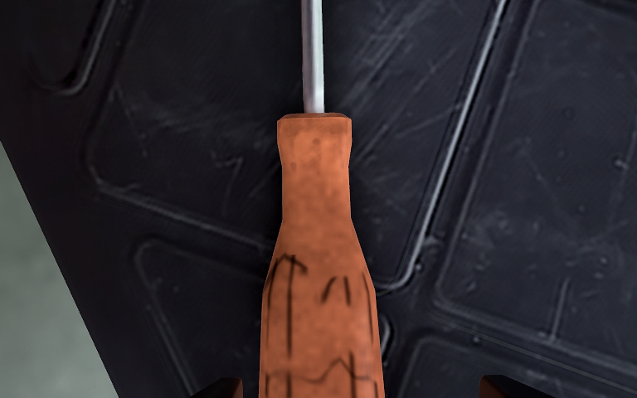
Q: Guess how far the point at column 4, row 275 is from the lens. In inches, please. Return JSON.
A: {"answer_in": 31.0}
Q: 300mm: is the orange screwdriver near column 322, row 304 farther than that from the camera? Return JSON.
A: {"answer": false}
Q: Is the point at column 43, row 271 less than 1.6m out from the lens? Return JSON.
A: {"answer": true}
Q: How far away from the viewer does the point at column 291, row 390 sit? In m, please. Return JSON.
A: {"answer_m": 0.126}
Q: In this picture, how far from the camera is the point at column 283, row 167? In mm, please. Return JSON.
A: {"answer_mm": 137}
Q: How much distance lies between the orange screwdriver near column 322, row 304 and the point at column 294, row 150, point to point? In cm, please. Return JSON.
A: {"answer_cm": 3.8}
